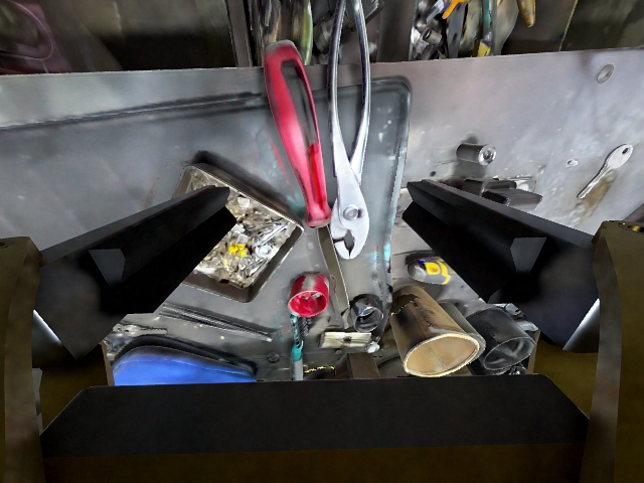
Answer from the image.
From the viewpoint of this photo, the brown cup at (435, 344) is 9.8 inches away.
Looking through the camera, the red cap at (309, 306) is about 9.3 inches away.
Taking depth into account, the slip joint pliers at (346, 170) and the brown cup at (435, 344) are 8.8 inches apart.
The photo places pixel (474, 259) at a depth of 2.6 inches.
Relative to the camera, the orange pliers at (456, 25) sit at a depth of 8.4 inches.
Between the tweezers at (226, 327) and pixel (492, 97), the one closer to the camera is pixel (492, 97).
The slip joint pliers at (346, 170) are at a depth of 6.7 inches.
